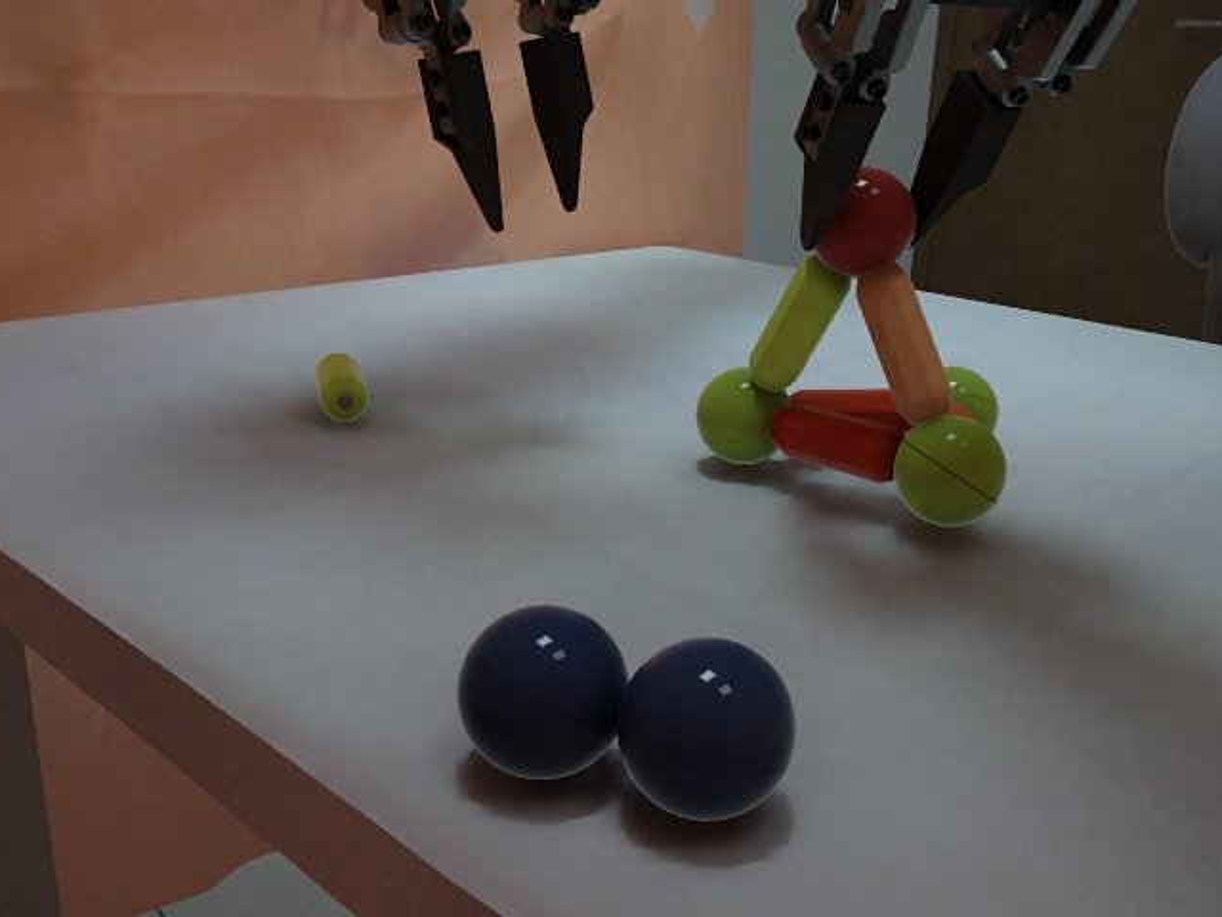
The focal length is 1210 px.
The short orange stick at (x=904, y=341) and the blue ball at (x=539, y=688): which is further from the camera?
The short orange stick.
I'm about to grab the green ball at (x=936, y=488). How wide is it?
34 mm.
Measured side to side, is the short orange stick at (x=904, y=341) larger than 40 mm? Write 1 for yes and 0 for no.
0
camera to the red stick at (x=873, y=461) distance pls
385 mm.
